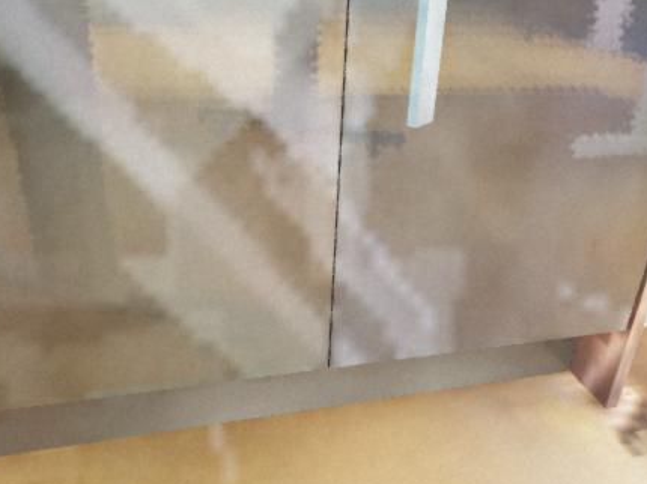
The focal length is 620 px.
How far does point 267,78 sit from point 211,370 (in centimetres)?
31.8

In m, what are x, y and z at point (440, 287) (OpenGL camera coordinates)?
(0.131, -0.051, -0.693)

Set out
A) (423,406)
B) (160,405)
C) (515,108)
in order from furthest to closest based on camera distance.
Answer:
(423,406) → (160,405) → (515,108)

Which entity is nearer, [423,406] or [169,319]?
[169,319]

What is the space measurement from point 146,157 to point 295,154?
13.4cm

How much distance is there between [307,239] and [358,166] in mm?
90

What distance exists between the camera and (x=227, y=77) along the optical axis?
52.9cm

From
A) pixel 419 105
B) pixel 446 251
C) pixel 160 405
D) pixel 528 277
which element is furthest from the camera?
pixel 160 405

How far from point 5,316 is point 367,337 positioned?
372 mm

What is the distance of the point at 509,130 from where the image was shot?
62.2 cm

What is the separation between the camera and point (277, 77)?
539 mm

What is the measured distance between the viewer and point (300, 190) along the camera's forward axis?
1.951 ft

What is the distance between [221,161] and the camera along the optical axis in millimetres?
562

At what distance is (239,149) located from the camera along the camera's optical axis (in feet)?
1.84

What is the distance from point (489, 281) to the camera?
0.71m

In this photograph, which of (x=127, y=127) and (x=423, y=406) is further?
(x=423, y=406)

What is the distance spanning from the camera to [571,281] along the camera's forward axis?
73.9 centimetres

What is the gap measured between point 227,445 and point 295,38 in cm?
50.3

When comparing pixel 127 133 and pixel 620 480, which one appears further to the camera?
pixel 620 480

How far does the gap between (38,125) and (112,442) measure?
434 mm

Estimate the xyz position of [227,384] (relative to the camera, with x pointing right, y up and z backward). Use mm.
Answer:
(-121, -179, -778)

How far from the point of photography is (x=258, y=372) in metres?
0.68

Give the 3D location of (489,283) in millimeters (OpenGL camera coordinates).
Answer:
(191, -47, -709)
